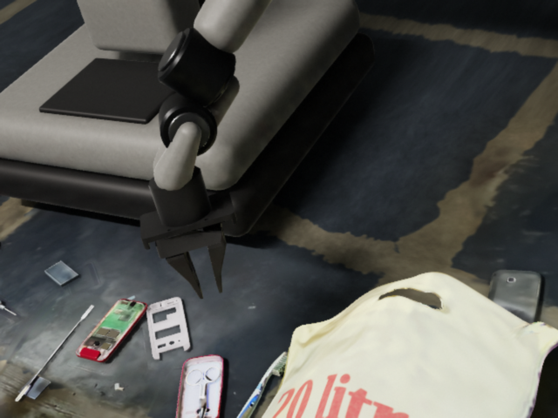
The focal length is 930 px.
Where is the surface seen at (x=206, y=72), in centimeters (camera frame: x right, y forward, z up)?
(-7.1, 91.4, 13.4)

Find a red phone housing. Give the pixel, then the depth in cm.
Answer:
[98, 340], 122.7 cm

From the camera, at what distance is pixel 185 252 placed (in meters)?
1.002

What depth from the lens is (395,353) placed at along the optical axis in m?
0.965

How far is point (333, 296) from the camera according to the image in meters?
1.217

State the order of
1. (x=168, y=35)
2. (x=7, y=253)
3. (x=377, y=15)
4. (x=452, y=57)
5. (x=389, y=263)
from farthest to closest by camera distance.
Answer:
(x=377, y=15), (x=452, y=57), (x=7, y=253), (x=168, y=35), (x=389, y=263)

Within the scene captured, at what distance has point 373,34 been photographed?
69.50 inches

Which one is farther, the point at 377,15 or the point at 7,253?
the point at 377,15

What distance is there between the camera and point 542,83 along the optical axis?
1.516 meters

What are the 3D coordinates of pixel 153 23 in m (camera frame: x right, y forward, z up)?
(-0.180, 1.331, 0.266)

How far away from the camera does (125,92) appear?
1.352 m

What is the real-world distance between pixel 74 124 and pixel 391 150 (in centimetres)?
48.3

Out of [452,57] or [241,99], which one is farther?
[452,57]

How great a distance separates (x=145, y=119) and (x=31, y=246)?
12.40 inches

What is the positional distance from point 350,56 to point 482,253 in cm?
44.2

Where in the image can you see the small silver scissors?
(202, 384)

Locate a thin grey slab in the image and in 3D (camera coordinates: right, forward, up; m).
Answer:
(64, 271), at (-0.315, 1.367, -0.091)

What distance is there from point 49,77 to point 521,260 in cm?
77.2

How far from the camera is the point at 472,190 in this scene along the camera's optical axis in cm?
133.3

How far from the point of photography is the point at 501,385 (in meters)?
0.967
